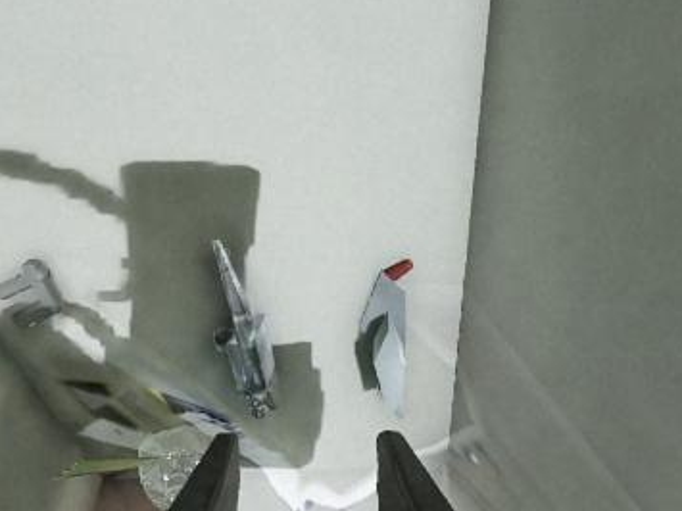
What's the camera's distance to point (181,56)? It's about 9.8 centimetres away.
which of point (331,179) and point (308,31) does the camera see from farther away The farther one is point (331,179).
In this picture, how far from the camera is point (243,463)? The camera is 20.4 centimetres from point (243,463).
Work out how far point (613,183) is from the camera's viewpoint. 9.3 centimetres, roughly.
